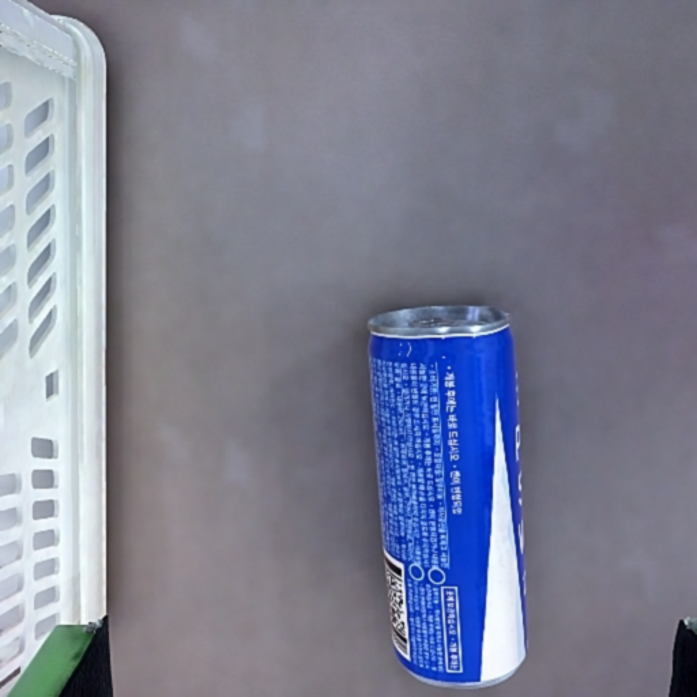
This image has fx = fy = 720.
For this frame, decide whether the end effector is aligned with the point at (603, 468) to within 2 in. Format: JSON Answer: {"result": false}
How should the TCP move, along its own three axes, to reach the point at (576, 219)? Give it in inches. No need to be exact. Format: JSON Use signs: + is right and down and forward. Answer: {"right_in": 3, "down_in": -3, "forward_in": 7}
The distance from the gripper fingertips to the blue can is what? Give it in inches. No need to be exact. Format: JSON Answer: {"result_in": 5}
With 10 in more along my pointing direction, would I still be short of the point at (234, 85)? Format: JSON Answer: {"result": false}
